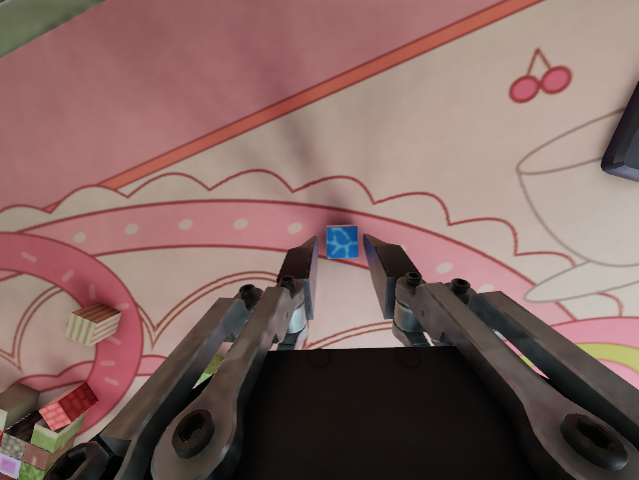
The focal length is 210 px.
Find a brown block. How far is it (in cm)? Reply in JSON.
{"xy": [35, 455], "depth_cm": 16.9}
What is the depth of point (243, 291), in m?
0.068
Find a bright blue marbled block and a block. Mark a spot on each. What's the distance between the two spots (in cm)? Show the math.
Bright blue marbled block: pixel (343, 245), depth ≈ 13.3 cm
Block: pixel (13, 401), depth ≈ 17.1 cm
Offset in the image plane ≈ 29.1 cm
Depth offset = 17.1 - 13.3 = 3.8 cm
Distance = sqrt(offset in the image plane^2 + depth offset^2) = sqrt(29.1^2 + 3.8^2) = 29.3 cm
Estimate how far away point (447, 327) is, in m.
0.049
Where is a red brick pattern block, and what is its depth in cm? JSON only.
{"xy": [70, 400], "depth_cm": 16.7}
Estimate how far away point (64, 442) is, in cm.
17.4
